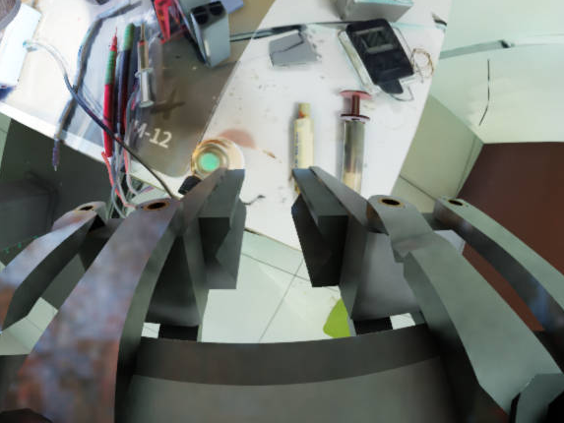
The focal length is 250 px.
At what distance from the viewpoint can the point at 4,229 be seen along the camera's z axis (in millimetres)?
348

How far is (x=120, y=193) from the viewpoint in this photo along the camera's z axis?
24.1cm

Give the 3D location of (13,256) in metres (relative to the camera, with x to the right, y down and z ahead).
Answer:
(-0.996, 0.157, 0.538)

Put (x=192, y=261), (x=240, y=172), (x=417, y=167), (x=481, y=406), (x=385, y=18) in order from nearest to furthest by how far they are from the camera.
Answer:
(x=481, y=406), (x=192, y=261), (x=240, y=172), (x=385, y=18), (x=417, y=167)

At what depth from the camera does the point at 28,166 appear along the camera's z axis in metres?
0.50

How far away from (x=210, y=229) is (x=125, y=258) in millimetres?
30

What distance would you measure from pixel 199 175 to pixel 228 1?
0.19m

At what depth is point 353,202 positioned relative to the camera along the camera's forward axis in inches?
2.56

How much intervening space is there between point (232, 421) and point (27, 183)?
88.4 cm

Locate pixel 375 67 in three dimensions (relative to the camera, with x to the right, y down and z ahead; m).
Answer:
(0.091, -0.139, 0.205)

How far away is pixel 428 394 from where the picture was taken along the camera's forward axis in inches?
0.61

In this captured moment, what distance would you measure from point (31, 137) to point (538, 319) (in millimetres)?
977

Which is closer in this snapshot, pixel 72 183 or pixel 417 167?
pixel 72 183

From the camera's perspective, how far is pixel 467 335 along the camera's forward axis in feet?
0.05

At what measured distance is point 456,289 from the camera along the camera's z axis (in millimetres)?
22

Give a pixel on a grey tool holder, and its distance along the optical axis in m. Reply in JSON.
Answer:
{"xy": [197, 0], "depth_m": 0.140}

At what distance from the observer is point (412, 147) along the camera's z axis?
3.363 ft

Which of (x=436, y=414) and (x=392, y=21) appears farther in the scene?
(x=392, y=21)
